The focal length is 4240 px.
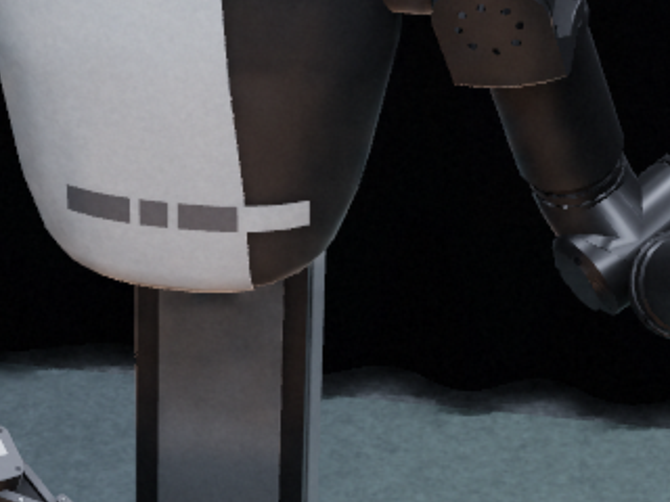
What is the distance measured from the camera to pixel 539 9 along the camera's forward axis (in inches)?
120.05

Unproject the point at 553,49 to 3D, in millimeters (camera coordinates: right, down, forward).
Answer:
(158, -146, 3079)

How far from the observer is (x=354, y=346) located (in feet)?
15.93

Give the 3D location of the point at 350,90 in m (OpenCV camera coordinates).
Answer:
(0.011, -0.117, 3.115)

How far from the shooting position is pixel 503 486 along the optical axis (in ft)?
15.62

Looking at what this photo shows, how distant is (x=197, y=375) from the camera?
3.53m

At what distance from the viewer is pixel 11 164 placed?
15.568 ft

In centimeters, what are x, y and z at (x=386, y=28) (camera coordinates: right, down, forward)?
(3.8, -16.3, 311.6)

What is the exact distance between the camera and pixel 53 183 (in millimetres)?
3181

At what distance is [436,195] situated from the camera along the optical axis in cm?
472.1

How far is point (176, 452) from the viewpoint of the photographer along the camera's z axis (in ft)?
11.72

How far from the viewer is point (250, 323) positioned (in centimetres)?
349.3
